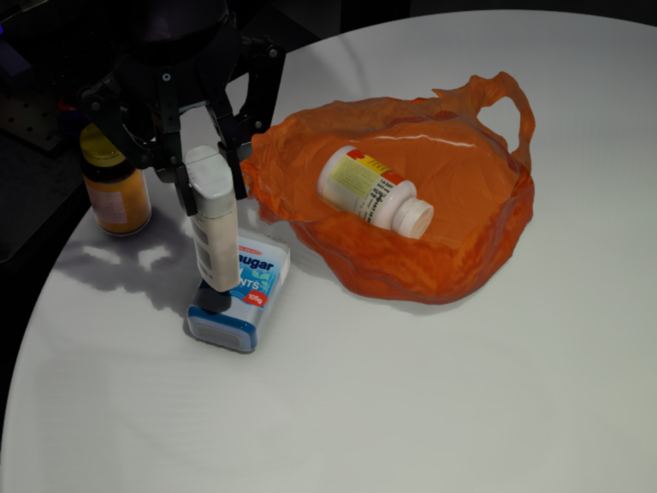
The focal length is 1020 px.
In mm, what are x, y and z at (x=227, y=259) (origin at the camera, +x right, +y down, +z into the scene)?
(-72, 10, 730)

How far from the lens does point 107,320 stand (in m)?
0.852

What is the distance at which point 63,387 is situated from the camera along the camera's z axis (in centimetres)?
81.6

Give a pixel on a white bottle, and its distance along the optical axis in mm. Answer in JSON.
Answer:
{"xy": [370, 182], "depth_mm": 868}

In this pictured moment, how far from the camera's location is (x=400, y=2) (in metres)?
2.221

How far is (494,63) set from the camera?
102.9 centimetres

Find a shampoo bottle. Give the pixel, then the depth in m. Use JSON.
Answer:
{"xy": [225, 251], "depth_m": 0.720}

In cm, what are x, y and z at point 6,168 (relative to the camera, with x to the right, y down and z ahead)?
(-34.3, -8.3, 108.3)

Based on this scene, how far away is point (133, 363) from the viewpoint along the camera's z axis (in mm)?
830

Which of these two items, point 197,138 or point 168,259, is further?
point 197,138

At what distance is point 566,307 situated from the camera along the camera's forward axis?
0.865m

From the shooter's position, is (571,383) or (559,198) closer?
(571,383)

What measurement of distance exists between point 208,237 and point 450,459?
259 mm

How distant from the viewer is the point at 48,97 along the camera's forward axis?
1130mm

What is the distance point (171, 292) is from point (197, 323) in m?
0.066

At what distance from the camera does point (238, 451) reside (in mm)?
787

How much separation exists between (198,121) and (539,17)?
1.238ft

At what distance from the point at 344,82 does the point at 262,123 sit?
1.160 ft

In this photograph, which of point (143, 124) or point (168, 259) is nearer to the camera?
point (168, 259)
